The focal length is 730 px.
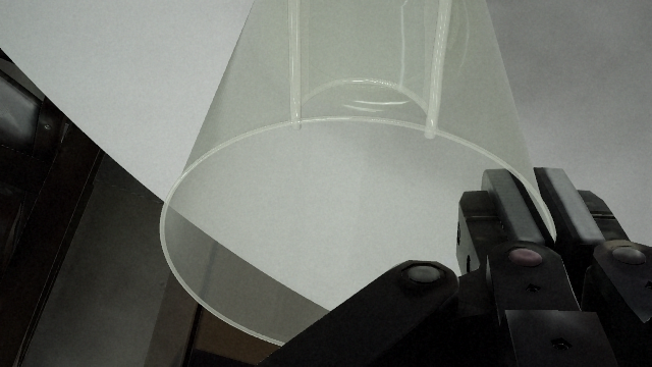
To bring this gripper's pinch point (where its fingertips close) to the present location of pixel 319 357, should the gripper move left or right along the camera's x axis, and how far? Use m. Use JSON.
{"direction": "left", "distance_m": 0.044}

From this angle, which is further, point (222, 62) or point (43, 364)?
point (43, 364)

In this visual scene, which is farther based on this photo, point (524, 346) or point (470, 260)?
point (470, 260)

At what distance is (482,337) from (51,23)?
0.200 m

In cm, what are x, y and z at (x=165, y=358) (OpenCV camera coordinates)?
(-19.8, 21.6, 90.3)

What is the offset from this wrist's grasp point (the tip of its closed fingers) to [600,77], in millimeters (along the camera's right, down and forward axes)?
(51, -43, 84)

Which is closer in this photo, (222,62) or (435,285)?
(435,285)

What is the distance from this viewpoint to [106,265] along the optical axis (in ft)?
4.097

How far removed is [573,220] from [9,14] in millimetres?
206

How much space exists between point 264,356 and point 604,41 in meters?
0.650

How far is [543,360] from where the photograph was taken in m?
0.091

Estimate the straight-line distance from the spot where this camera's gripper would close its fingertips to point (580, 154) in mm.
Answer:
126

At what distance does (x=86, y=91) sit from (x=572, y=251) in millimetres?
206

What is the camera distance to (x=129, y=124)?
0.291 m

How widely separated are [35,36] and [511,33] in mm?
166

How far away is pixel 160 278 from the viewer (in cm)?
128.2

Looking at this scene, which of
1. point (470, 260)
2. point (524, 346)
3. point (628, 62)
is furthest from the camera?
point (628, 62)

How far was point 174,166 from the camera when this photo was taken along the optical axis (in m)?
0.307

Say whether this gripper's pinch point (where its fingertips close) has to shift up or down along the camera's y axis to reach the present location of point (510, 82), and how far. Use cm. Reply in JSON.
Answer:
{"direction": "up", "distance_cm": 4.2}

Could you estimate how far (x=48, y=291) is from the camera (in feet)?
3.474

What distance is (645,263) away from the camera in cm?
12.2

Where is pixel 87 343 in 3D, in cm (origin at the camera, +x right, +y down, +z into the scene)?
(-37.7, 25.2, 115.7)

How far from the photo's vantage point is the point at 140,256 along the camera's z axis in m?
1.289

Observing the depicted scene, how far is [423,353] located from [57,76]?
207 mm

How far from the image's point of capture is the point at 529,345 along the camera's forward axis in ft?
0.309

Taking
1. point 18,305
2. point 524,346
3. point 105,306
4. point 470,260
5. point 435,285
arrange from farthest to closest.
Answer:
1. point 105,306
2. point 18,305
3. point 470,260
4. point 435,285
5. point 524,346

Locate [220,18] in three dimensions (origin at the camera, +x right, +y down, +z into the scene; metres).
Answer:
(-0.036, -0.056, 0.248)
